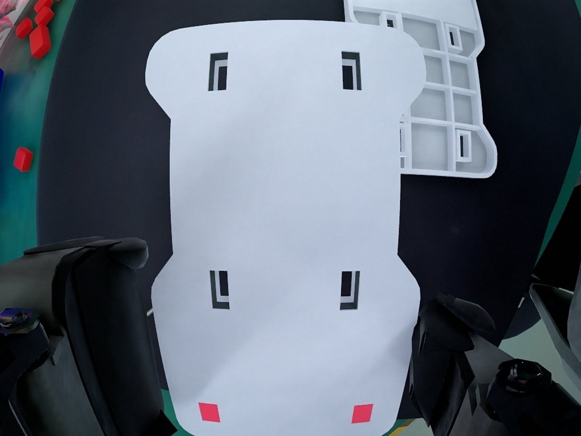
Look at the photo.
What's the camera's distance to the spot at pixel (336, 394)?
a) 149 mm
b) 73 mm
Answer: b
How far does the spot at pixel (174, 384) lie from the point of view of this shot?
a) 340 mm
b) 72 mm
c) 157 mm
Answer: b
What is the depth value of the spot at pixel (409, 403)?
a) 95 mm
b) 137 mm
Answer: b
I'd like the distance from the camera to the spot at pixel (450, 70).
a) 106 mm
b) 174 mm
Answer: a
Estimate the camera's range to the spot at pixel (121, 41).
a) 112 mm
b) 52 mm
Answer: a
